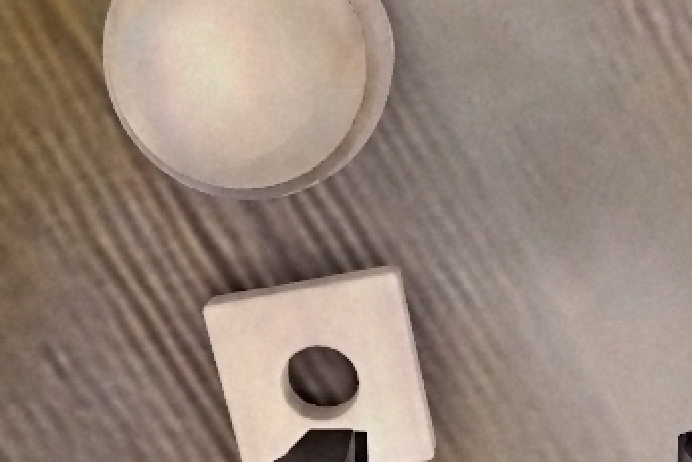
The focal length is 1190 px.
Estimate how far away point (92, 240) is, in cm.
26.2
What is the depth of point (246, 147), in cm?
18.4
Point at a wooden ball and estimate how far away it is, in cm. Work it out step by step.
Pixel: (238, 88)
Opposite edges: (109, 59), (364, 59)
Span in the image = 364 - 109 = 255 px
Physical span: about 3.9 cm
Depth = focal length * physical span / span in the image = 1190 * 3.9 / 255 = 18.2 cm
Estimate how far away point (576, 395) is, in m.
0.271
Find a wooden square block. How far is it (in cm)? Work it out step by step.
Pixel: (403, 431)
Opposite edges: (224, 396), (418, 360)
Span in the image = sqrt((418 - 224)^2 + (396 - 360)^2) = 197 px
Physical span: about 4.3 cm
Depth = focal length * physical span / span in the image = 1190 * 4.3 / 197 = 26.0 cm
